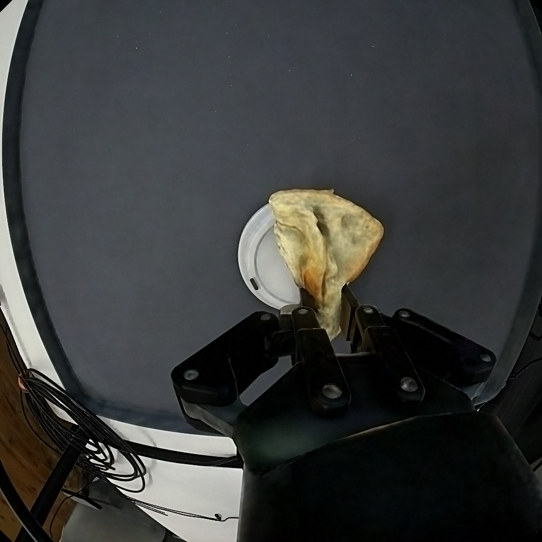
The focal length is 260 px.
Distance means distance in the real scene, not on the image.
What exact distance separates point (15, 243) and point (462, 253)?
0.463 m

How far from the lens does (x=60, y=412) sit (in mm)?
312

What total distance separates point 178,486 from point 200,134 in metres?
0.555

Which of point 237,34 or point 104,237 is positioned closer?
point 237,34

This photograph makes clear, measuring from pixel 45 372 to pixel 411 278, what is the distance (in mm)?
509

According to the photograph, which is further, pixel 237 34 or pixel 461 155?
pixel 461 155

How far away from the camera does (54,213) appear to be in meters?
0.190

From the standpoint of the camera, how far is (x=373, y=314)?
11.8 centimetres

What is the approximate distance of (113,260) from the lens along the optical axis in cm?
20.6

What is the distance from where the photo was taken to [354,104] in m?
0.160

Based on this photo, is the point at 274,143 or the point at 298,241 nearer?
the point at 298,241

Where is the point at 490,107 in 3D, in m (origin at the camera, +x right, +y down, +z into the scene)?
(0.209, -0.155, 0.146)

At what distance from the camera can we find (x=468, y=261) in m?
0.199

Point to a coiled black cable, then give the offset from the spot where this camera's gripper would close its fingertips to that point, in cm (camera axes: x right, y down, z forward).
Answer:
(27, 382), offset (-44.0, 16.9, 9.5)

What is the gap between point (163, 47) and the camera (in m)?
0.142

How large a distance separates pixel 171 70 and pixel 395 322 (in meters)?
0.234

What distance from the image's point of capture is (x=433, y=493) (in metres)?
0.022

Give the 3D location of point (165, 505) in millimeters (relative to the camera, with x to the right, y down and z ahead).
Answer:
(-257, 574, 410)
